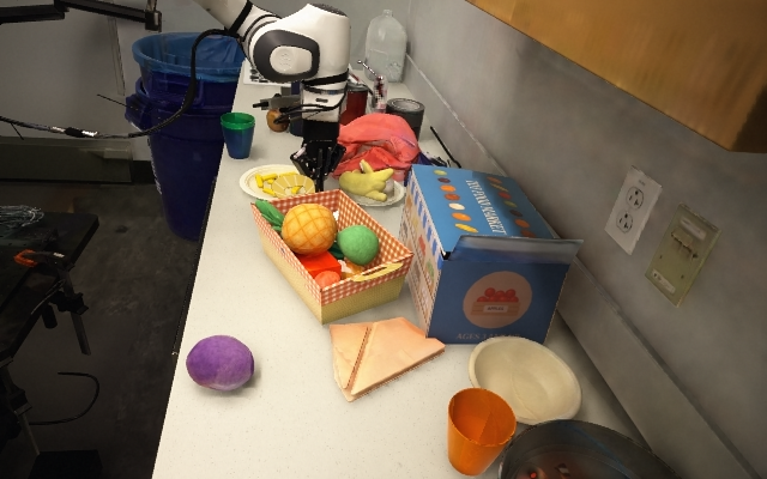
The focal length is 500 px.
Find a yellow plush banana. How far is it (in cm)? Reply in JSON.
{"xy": [376, 181], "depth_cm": 111.5}
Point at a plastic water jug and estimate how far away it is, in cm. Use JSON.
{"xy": [386, 30], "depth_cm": 184.3}
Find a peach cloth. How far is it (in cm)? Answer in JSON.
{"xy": [402, 341], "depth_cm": 75.4}
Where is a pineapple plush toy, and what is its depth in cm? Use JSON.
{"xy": [303, 237], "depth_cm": 79.3}
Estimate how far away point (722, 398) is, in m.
0.574
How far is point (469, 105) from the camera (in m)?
1.333
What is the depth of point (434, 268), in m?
0.728
